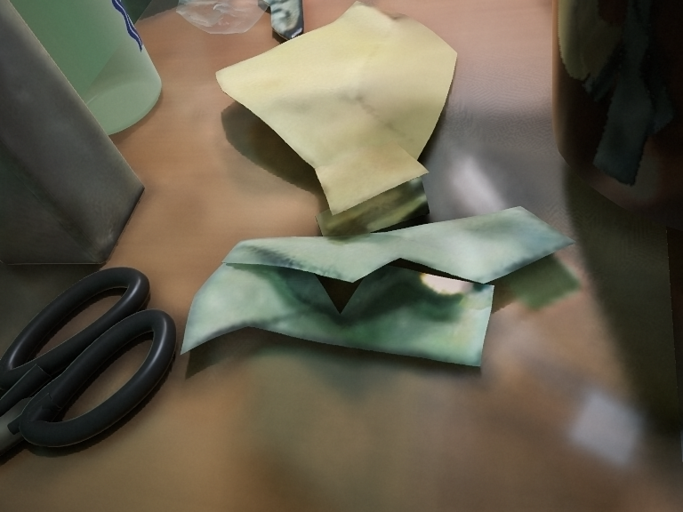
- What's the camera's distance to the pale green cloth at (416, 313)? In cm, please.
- 22.9 centimetres
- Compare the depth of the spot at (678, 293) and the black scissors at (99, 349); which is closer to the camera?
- the spot at (678, 293)
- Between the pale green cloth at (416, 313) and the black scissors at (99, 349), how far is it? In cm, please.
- 13.2 centimetres
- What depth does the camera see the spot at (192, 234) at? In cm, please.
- 29.4 centimetres
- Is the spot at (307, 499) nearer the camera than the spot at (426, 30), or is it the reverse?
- the spot at (307, 499)
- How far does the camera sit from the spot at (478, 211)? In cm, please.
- 25.8 centimetres
